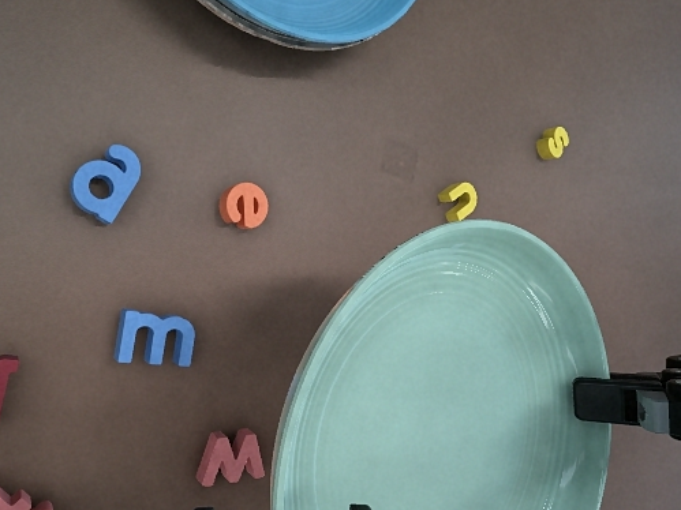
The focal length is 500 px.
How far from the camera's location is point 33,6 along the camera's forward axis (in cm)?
21.6

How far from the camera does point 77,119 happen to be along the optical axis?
22.7 cm

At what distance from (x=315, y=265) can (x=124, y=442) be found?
0.474 ft

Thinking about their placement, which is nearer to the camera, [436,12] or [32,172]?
[32,172]

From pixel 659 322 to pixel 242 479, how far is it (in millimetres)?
472

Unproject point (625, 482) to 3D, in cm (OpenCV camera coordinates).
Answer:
(27.6, 22.3, 52.1)

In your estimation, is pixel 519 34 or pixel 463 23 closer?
pixel 463 23

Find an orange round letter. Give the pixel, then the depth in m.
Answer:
[250,209], 0.268 m

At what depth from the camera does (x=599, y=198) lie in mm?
485

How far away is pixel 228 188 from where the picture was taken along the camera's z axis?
0.27 metres

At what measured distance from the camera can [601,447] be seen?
273mm

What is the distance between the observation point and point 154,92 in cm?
24.9

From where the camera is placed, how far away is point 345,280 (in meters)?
0.32

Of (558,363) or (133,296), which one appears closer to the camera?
(133,296)

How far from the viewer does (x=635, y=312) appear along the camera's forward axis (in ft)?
1.72

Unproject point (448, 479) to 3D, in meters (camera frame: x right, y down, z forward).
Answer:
(0.049, 0.105, 0.238)

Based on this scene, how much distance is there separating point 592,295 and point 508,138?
0.574ft

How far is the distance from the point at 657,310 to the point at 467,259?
0.41 meters
